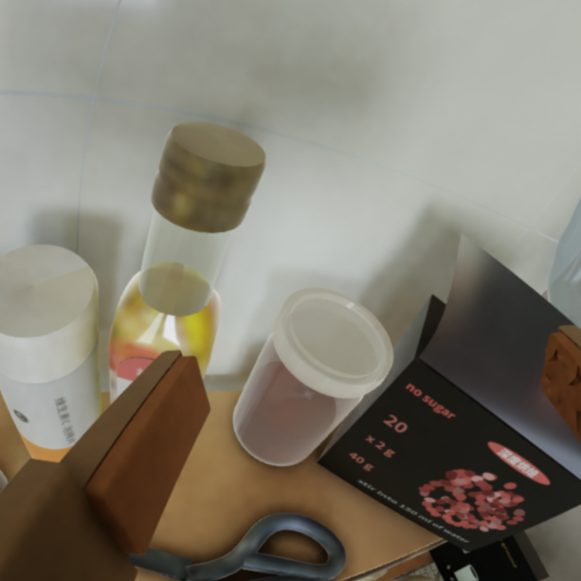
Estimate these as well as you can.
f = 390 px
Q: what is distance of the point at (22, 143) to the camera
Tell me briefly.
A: The depth is 13.3 centimeters.
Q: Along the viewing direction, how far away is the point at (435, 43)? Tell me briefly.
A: Roughly 14.8 centimeters.
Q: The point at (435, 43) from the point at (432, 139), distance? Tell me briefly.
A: I get 5.6 centimeters.
